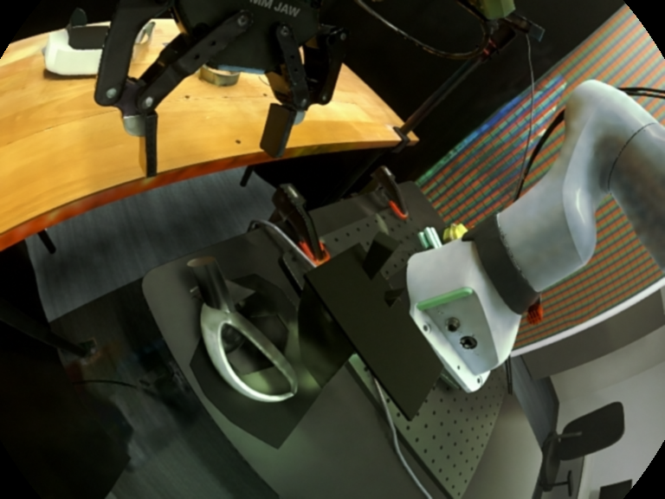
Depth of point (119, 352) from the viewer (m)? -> 0.710 metres
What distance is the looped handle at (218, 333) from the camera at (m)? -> 0.191 metres
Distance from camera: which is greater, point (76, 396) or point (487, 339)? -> point (76, 396)
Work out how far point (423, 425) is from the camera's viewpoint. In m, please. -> 0.280 metres
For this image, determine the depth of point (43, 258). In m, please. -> 0.628 metres
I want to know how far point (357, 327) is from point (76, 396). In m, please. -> 1.088 metres
